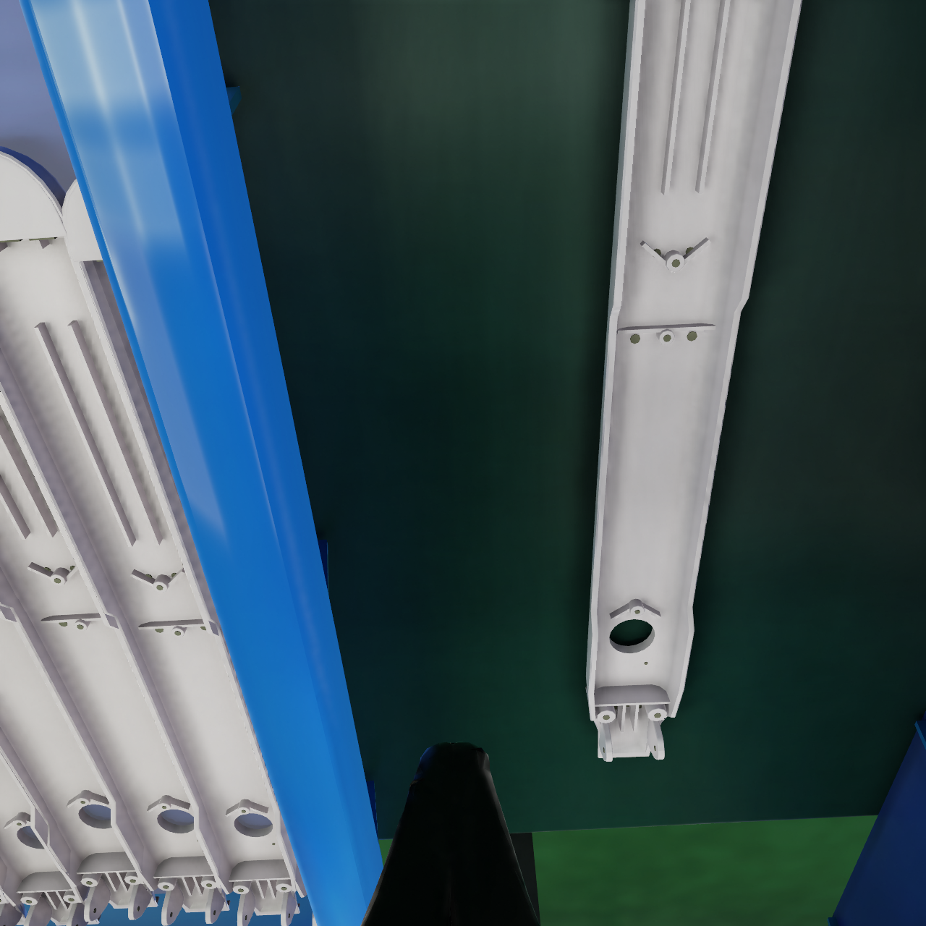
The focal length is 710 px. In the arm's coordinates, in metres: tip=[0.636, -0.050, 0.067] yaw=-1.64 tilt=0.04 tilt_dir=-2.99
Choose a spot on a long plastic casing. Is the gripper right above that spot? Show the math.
Long plastic casing: pixel (38, 733)
Where the gripper would land: (454, 430)
Offset right in the image ≈ -0.131 m
Offset up in the image ≈ -0.102 m
Image right, in the arm's axes = (cos(yaw), sin(yaw)) = (cos(-1.64), sin(-1.64)) = (-0.069, -0.998)
Image up, in the arm's axes = (-sin(yaw), cos(yaw)) = (0.998, -0.069)
Move = offset right × image right + offset up × image up = -0.131 × (-0.069, -0.998) + (-0.102) × (0.998, -0.069) = (-0.093, 0.138) m
New position = tip + move = (0.636, -0.050) + (-0.093, 0.138) = (0.543, 0.088) m
Length of the move = √((-0.093)² + 0.138²) = 0.166 m
Lined up (within 0.02 m)? 0.166 ≥ 0.02, so no
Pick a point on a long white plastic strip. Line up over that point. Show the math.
Long white plastic strip: pixel (681, 290)
Where the gripper would land: (454, 430)
Offset right in the image ≈ 0.051 m
Offset up in the image ≈ 0.038 m
Image right, in the arm's axes = (cos(yaw), sin(yaw)) = (cos(-1.64), sin(-1.64)) = (-0.069, -0.998)
Image up, in the arm's axes = (-sin(yaw), cos(yaw)) = (0.998, -0.069)
Move = offset right × image right + offset up × image up = 0.051 × (-0.069, -0.998) + 0.038 × (0.998, -0.069) = (0.034, -0.054) m
New position = tip + move = (0.636, -0.050) + (0.034, -0.054) = (0.670, -0.104) m
Length of the move = √(0.034² + (-0.054)²) = 0.064 m
Lined up before moving (within 0.02 m)? 0.064 ≥ 0.02, so no
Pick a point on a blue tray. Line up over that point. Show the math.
Blue tray: pixel (127, 166)
Where the gripper would land: (454, 430)
Offset right in the image ≈ -0.032 m
Offset up in the image ≈ 0.076 m
Image right, in the arm's axes = (cos(yaw), sin(yaw)) = (cos(-1.64), sin(-1.64)) = (-0.069, -0.998)
Image up, in the arm's axes = (-sin(yaw), cos(yaw)) = (0.998, -0.069)
Move = offset right × image right + offset up × image up = -0.032 × (-0.069, -0.998) + 0.076 × (0.998, -0.069) = (0.078, 0.027) m
New position = tip + move = (0.636, -0.050) + (0.078, 0.027) = (0.714, -0.023) m
Length of the move = √(0.078² + 0.027²) = 0.083 m
Lined up before moving (within 0.02 m)? 0.083 ≥ 0.02, so no
